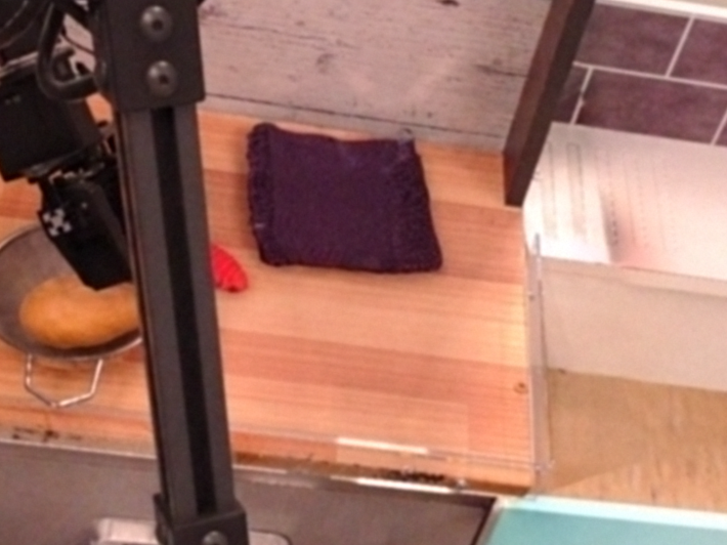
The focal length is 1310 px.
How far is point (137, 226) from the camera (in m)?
0.365
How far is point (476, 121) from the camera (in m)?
0.817
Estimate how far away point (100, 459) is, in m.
0.729
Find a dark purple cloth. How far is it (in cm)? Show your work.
Location: (315, 174)
Edges: (247, 193), (429, 205)
Apparent size = √((429 − 247)² + (205 − 193)²) = 182 px
True size ≈ 10.9 cm
Depth = focal length × true size / apparent size = 1310 × 10.9 / 182 = 78.5 cm
